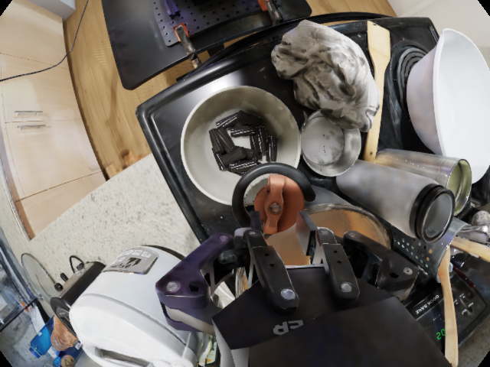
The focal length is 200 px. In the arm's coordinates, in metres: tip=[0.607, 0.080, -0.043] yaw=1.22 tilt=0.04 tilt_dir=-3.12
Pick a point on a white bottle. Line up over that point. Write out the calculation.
White bottle: pixel (394, 195)
Where the gripper would land: (274, 211)
Gap right in the image ≈ 0.141 m
Gap up in the image ≈ 0.016 m
Image right, in the arm's axes = (cos(yaw), sin(yaw)) = (cos(1.22), sin(1.22)) = (0.344, 0.939)
Image up, in the arm's axes = (-sin(yaw), cos(yaw)) = (-0.939, 0.344)
Move = gap right × image right + gap up × image up = 0.141 × (0.344, 0.939) + 0.016 × (-0.939, 0.344) = (0.033, 0.138) m
Target = tip + move = (0.607, 0.080) + (0.033, 0.138) = (0.640, 0.218) m
Length of the move = √(0.033² + 0.138²) = 0.142 m
Lined up already (within 0.02 m)? 0.142 ≥ 0.02, so no
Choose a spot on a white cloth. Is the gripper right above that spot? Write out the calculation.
White cloth: pixel (308, 48)
Where the gripper would land: (274, 211)
Gap right in the image ≈ 0.056 m
Gap up in the image ≈ 0.200 m
Image right, in the arm's axes = (cos(yaw), sin(yaw)) = (cos(1.22), sin(1.22)) = (0.344, 0.939)
Image up, in the arm's axes = (-sin(yaw), cos(yaw)) = (-0.939, 0.344)
Move = gap right × image right + gap up × image up = 0.056 × (0.344, 0.939) + 0.200 × (-0.939, 0.344) = (-0.169, 0.121) m
Target = tip + move = (0.607, 0.080) + (-0.169, 0.121) = (0.438, 0.201) m
Length of the move = √((-0.169)² + 0.121²) = 0.208 m
Lined up (within 0.02 m)? 0.208 ≥ 0.02, so no
